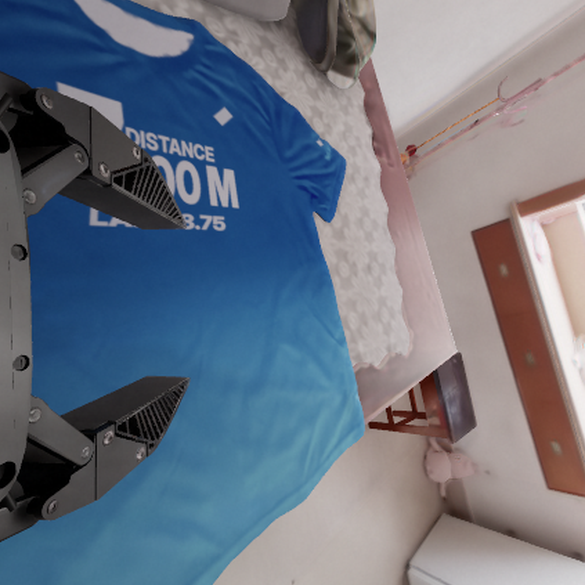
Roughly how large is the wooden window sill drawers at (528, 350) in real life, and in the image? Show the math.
Actual span: about 147.0 cm
Opposite edges: (490, 225), (572, 494)
Span in the image = sqrt((572 - 490)^2 + (494 - 225)^2) = 281 px
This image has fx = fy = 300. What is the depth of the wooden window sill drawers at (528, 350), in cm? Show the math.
Depth = focal length * actual span / span in the image = 300 * 147.0 / 281 = 156.9 cm
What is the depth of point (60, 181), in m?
0.090
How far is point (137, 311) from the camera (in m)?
0.315
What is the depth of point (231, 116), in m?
0.446
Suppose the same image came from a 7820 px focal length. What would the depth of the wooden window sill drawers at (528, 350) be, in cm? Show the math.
Depth = focal length * actual span / span in the image = 7820 * 147.0 / 281 = 4090.9 cm
